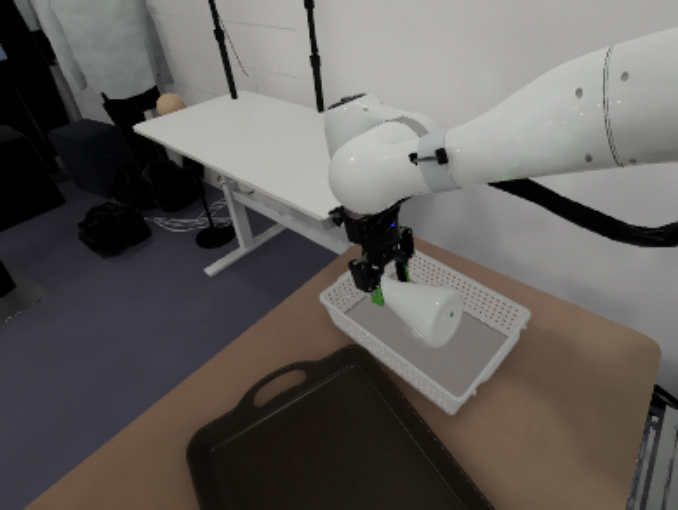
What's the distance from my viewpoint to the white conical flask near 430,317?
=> Roughly 0.61 meters.
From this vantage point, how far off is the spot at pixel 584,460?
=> Maybe 0.52 meters.
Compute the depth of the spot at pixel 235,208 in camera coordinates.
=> 2.09 meters from the camera.
